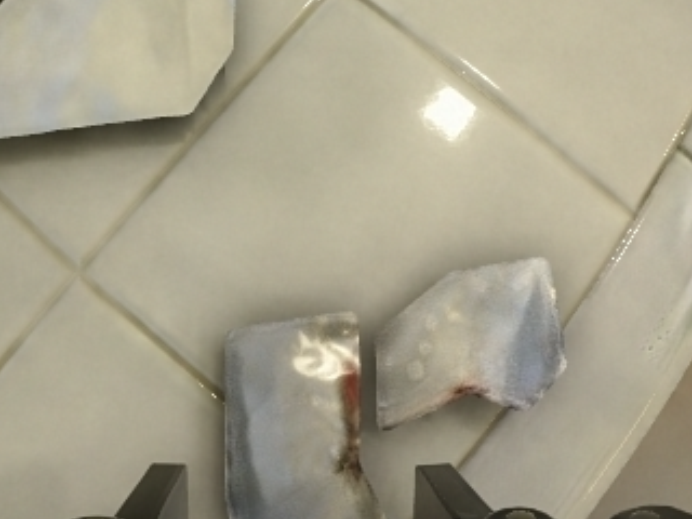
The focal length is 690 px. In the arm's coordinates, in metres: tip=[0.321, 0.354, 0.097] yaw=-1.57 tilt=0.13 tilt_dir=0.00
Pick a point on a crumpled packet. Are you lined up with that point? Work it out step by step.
Crumpled packet: at (297, 383)
Where the gripper would land: (298, 485)
Error right in the image ≈ 0.000 m
Error up in the image ≈ 0.025 m
Image right, in the arm's axes = (cos(yaw), sin(yaw)) = (cos(-1.57), sin(-1.57)) = (0.001, -1.000)
Image up, in the arm's axes = (-sin(yaw), cos(yaw)) = (1.000, 0.001)
Move = error right × image right + error up × image up = 0.000 × (0.001, -1.000) + 0.025 × (1.000, 0.001) = (0.025, 0.000) m
Goal = tip + move = (0.321, 0.354) + (0.025, 0.000) = (0.346, 0.354) m
Length of the move = √(0.025² + 0.000²) = 0.025 m
Lined up (within 0.02 m)? 0.025 ≥ 0.02, so no
